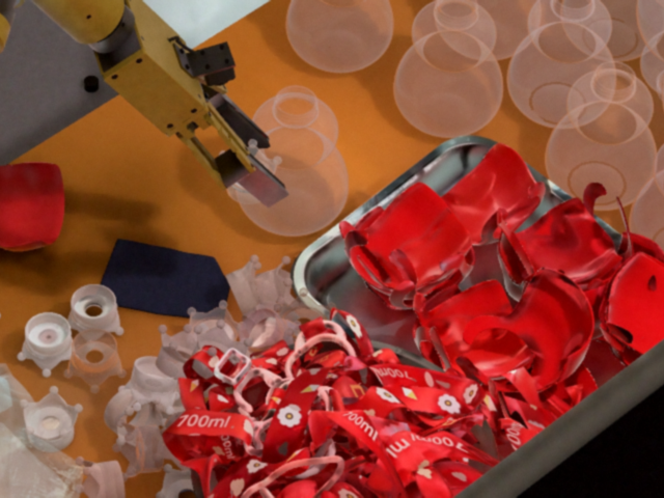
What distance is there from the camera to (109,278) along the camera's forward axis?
8.102ft

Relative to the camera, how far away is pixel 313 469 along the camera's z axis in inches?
87.52

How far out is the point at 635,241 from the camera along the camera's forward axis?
2.447m

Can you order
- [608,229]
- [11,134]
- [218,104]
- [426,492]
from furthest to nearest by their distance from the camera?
[11,134], [608,229], [218,104], [426,492]

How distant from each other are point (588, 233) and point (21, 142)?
72.6 centimetres

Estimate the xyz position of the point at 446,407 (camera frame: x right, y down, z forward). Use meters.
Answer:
(0.092, 0.127, 2.275)

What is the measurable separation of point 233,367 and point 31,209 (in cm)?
30.8

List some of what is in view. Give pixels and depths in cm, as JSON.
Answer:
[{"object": "upturned white cap", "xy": [78, 299], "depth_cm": 243.1}, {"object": "red printed fabric", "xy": [206, 438], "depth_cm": 228.1}, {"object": "bottle", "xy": [427, 89], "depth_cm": 254.5}, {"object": "red curved plastic shell", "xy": [547, 323], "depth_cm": 237.7}]

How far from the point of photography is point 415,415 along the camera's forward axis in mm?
2286

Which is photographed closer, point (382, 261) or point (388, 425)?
point (388, 425)

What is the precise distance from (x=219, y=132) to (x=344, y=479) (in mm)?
293

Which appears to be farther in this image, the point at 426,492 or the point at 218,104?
the point at 218,104

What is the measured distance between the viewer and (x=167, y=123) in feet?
7.302

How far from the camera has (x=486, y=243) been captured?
247.9 cm

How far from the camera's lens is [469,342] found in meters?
2.359

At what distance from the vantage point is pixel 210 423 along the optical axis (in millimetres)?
2252

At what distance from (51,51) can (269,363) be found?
0.801 metres

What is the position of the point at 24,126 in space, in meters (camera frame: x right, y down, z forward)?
(-0.320, -0.128, 2.951)
